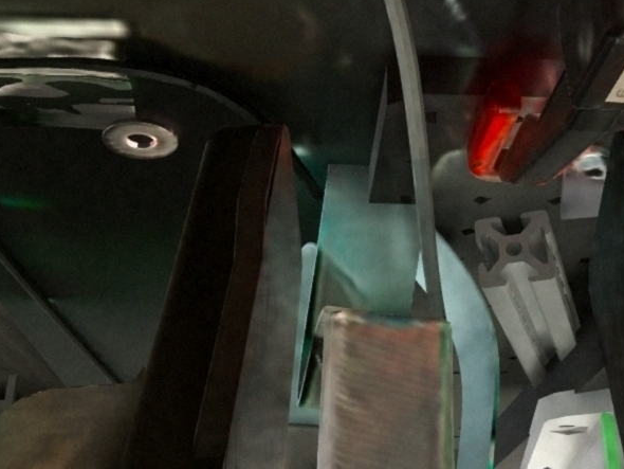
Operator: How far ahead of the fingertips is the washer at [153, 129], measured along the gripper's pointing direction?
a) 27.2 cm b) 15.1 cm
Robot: b)
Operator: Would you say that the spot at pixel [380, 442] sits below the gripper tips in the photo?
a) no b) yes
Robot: b)
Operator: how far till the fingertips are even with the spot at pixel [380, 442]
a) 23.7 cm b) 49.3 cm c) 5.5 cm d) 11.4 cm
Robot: c)
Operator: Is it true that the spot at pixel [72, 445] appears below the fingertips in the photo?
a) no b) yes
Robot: b)
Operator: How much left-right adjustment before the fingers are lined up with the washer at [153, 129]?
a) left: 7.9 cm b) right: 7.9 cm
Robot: a)
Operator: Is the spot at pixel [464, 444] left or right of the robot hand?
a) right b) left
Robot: a)
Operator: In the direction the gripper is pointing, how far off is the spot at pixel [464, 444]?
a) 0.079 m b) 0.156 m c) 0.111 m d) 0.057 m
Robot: c)
